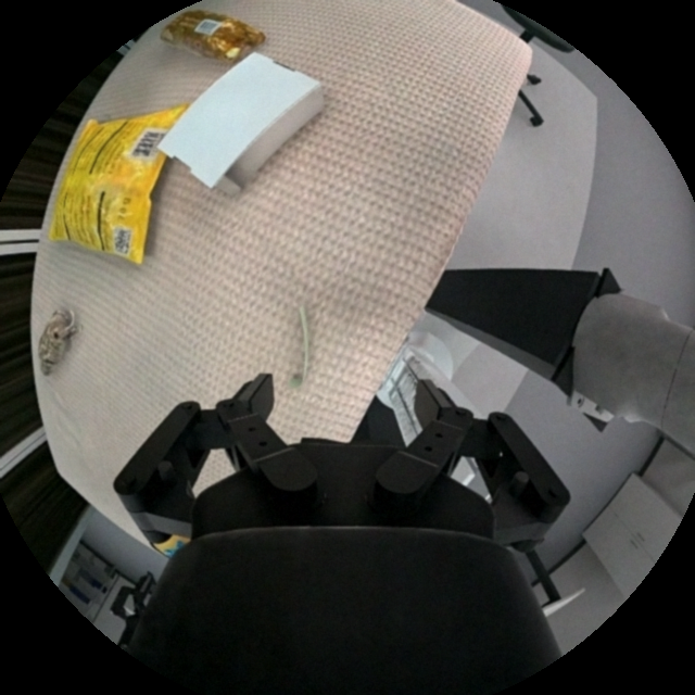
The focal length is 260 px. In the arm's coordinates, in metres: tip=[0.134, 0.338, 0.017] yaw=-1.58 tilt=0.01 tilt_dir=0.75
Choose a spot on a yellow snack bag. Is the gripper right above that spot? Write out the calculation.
Yellow snack bag: pixel (92, 218)
Spot straight below the gripper: (345, 350)
Offset right in the picture ~ -0.258 m
Offset up in the picture ~ 0.138 m
Picture right, in the arm's axes = (cos(yaw), sin(yaw)) = (cos(-1.58), sin(-1.58)) = (-0.009, -1.000)
Picture up, in the arm's axes = (-sin(yaw), cos(yaw)) = (1.000, -0.009)
Move = offset right * picture right + offset up * picture up = -0.258 * (-0.009, -1.000) + 0.138 * (1.000, -0.009) = (0.140, 0.257) m
Target = tip + move = (0.134, 0.338) + (0.140, 0.257) = (0.274, 0.595) m
Length of the move = sqrt(0.140**2 + 0.257**2) = 0.293 m
Lined up (within 0.02 m)? 0.293 >= 0.02, so no
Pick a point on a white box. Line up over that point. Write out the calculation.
White box: pixel (234, 119)
Spot straight below the gripper: (345, 350)
Offset right in the picture ~ -0.099 m
Offset up in the picture ~ 0.201 m
Picture right, in the arm's axes = (cos(yaw), sin(yaw)) = (cos(-1.58), sin(-1.58)) = (-0.009, -1.000)
Picture up, in the arm's axes = (-sin(yaw), cos(yaw)) = (1.000, -0.009)
Move = offset right * picture right + offset up * picture up = -0.099 * (-0.009, -1.000) + 0.201 * (1.000, -0.009) = (0.202, 0.097) m
Target = tip + move = (0.134, 0.338) + (0.202, 0.097) = (0.336, 0.435) m
Length of the move = sqrt(0.202**2 + 0.097**2) = 0.224 m
Lined up to begin with (within 0.02 m)? 0.224 >= 0.02, so no
